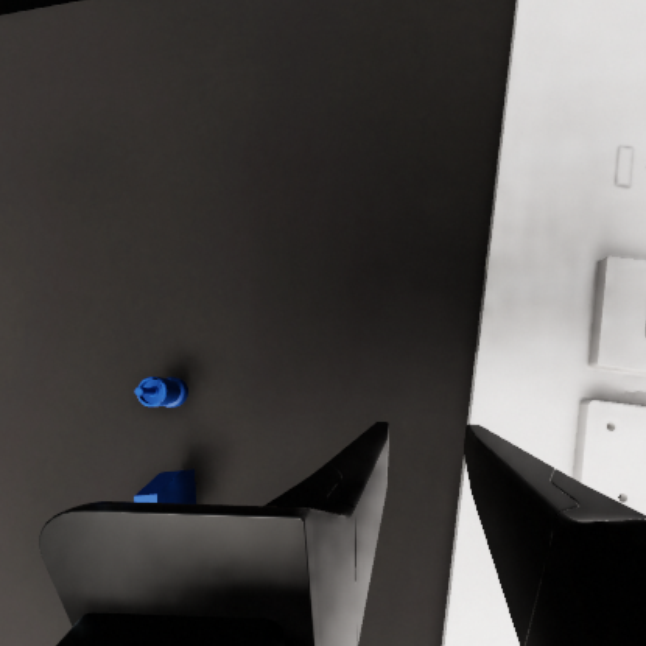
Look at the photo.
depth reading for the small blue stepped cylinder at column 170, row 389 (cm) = 16.2
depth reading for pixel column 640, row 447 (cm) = 10.4
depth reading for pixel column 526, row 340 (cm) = 13.4
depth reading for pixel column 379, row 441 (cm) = 8.1
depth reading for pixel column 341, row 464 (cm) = 6.8
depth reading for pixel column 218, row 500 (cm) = 15.6
